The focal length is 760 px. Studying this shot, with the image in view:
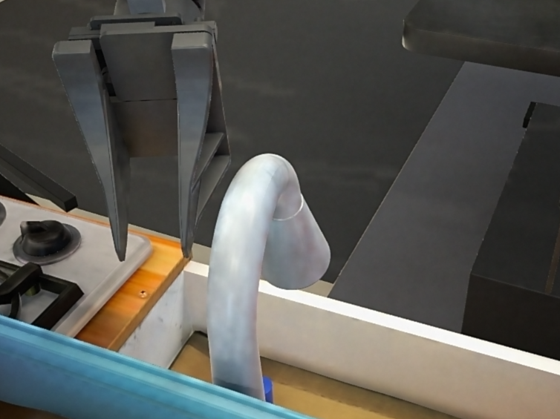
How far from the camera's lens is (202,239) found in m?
1.484

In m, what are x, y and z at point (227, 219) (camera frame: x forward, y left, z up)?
(0.286, 0.019, -0.004)

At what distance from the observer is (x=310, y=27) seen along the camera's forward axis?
7.278 ft

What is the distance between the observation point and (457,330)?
127.4 cm

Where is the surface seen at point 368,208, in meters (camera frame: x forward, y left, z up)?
(1.541, -0.180, 0.003)

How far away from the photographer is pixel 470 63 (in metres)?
2.014

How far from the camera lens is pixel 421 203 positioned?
1546mm

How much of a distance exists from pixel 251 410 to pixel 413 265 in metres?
1.158

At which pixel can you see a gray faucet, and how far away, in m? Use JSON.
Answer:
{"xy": [290, 239], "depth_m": 0.359}

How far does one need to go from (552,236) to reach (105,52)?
3.224 ft

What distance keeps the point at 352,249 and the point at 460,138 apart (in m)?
0.465

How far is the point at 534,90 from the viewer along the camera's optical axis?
188.8 cm

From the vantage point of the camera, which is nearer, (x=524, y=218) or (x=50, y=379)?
(x=50, y=379)

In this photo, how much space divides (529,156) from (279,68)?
32.35 inches

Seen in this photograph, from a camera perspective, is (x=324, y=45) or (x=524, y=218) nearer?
(x=524, y=218)

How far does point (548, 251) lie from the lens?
1201mm

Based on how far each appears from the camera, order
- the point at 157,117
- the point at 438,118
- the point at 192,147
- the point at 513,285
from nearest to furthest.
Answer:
the point at 192,147
the point at 157,117
the point at 513,285
the point at 438,118

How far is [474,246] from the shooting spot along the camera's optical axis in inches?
56.55
